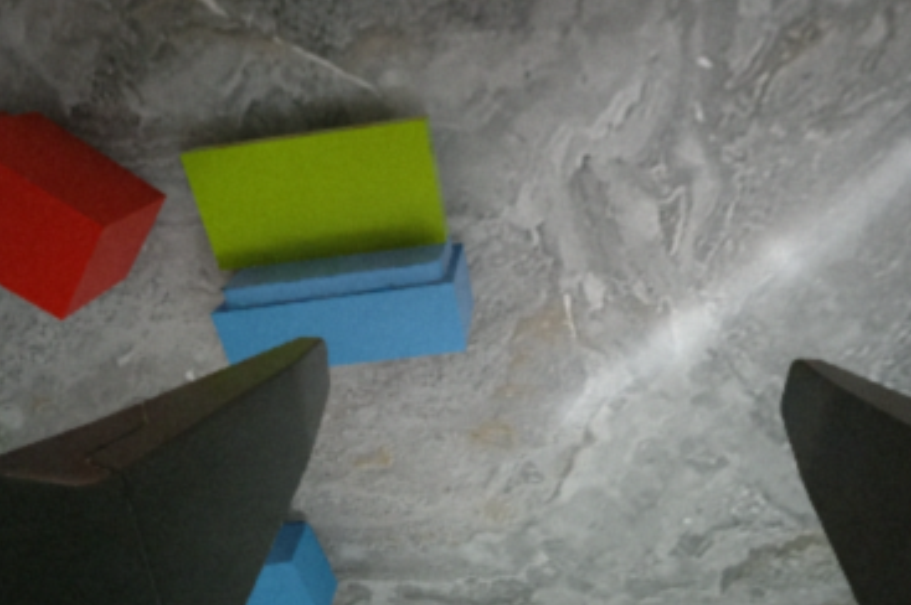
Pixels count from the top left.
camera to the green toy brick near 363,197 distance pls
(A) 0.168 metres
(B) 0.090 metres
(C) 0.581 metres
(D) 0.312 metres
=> (A)
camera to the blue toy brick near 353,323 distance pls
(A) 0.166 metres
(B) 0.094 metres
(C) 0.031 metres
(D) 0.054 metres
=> (A)
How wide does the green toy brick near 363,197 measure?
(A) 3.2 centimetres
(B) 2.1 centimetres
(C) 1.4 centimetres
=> (A)
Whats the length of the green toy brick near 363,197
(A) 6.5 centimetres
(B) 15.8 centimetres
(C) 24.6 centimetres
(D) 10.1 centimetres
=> (A)
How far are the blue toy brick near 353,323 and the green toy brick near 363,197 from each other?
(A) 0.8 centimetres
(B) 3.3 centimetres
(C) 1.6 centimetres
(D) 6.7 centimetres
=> (B)
